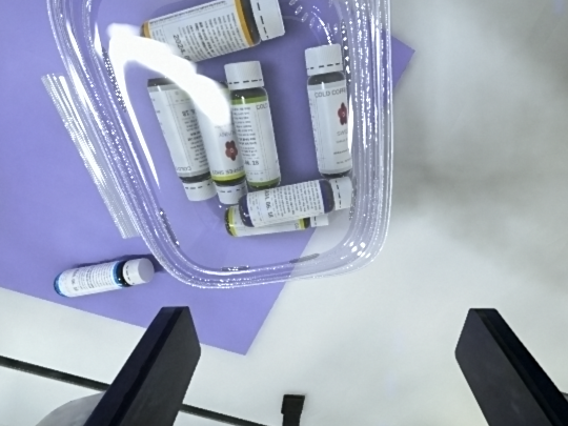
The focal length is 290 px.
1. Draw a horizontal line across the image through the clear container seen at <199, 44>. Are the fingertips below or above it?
below
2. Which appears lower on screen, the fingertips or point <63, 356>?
point <63, 356>
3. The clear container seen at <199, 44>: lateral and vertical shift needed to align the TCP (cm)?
5.5 cm left, then 8.0 cm up
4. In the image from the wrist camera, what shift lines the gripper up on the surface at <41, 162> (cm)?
20.8 cm left, then 1.2 cm up
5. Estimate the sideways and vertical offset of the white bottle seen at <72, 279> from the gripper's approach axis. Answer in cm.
20.9 cm left, then 8.2 cm down
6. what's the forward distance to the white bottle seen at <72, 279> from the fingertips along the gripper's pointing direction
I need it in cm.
12.0 cm
